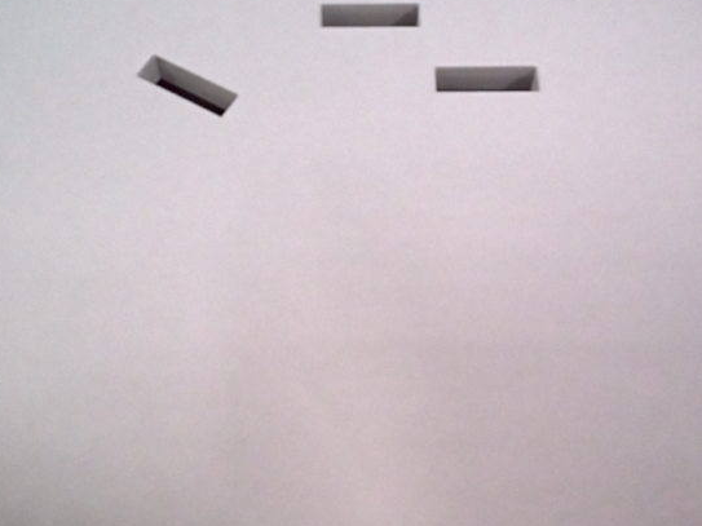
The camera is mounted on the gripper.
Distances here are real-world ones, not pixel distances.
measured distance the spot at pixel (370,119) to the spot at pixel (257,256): 14 millimeters
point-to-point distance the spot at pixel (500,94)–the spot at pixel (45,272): 36 millimeters
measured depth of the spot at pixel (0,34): 77 millimeters
